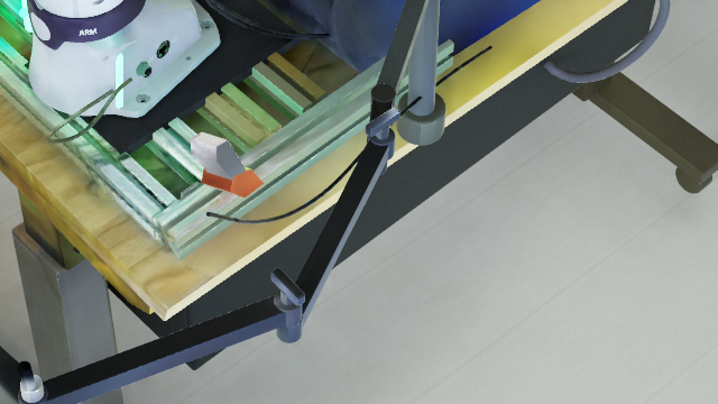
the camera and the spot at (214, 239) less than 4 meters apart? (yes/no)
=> Yes.
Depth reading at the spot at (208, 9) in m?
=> 2.14 meters.
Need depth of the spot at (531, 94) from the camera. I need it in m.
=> 2.54 meters.
